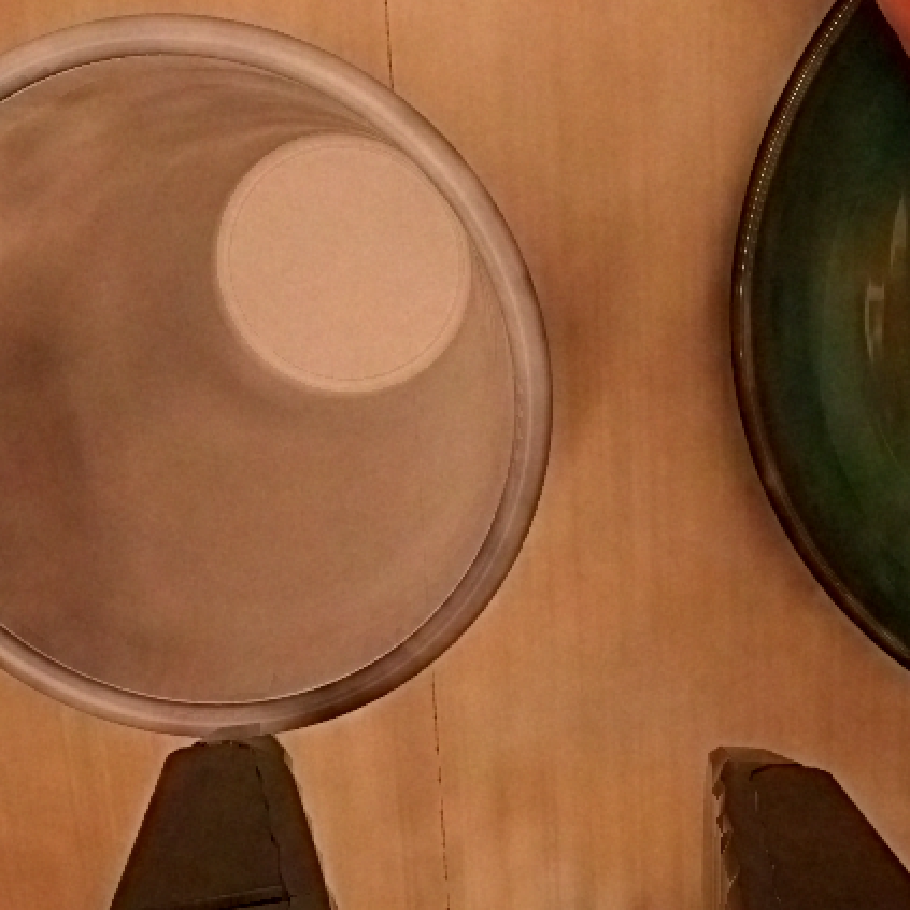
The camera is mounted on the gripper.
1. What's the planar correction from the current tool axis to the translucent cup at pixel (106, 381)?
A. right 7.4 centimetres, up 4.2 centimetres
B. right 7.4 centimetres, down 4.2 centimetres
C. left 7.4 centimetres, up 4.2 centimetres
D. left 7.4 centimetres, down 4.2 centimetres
C. left 7.4 centimetres, up 4.2 centimetres
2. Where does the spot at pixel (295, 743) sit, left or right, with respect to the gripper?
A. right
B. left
B. left
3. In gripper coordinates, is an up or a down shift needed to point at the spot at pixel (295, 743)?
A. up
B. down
B. down
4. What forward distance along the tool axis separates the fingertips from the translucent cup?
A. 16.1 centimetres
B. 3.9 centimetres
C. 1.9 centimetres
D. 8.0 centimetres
D. 8.0 centimetres
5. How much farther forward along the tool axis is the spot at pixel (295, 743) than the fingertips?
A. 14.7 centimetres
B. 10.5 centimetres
A. 14.7 centimetres
